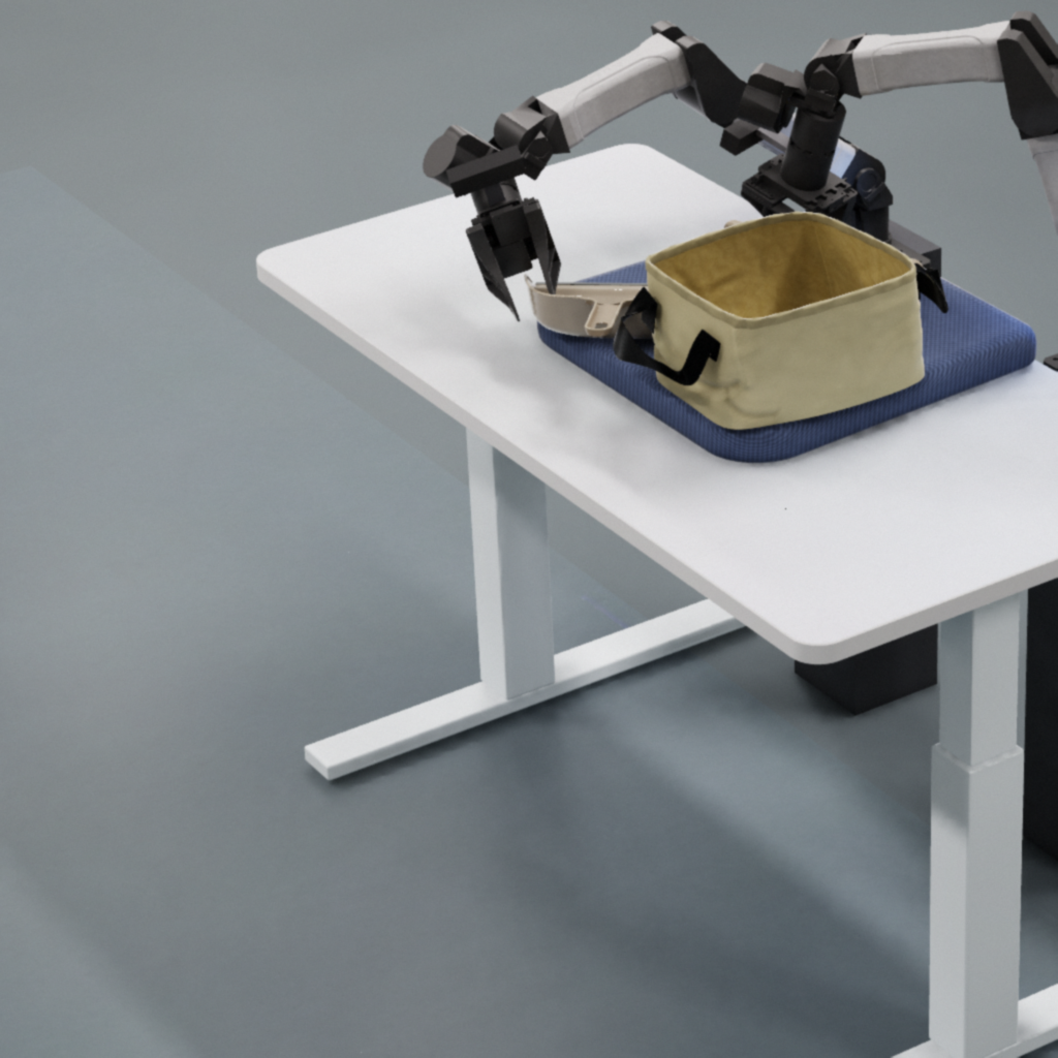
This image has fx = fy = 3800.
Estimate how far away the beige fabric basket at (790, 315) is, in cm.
444.3
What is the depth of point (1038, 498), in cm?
418.5
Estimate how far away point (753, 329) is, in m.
4.175
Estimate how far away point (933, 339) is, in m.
4.436
